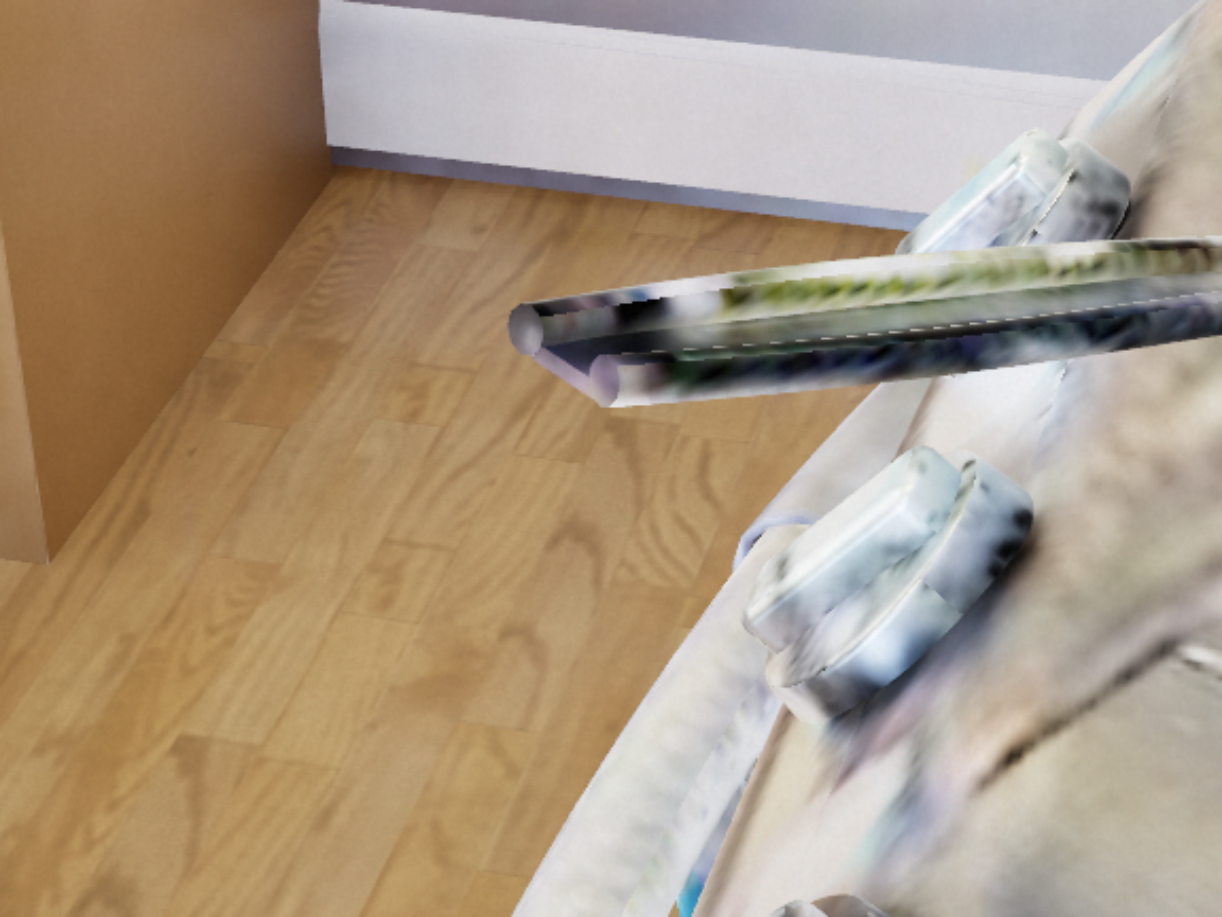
From one end to the other, the stove knob at (947, 529) is roughly 56 mm.
The depth at the stove knob at (947, 529) is 525 mm.
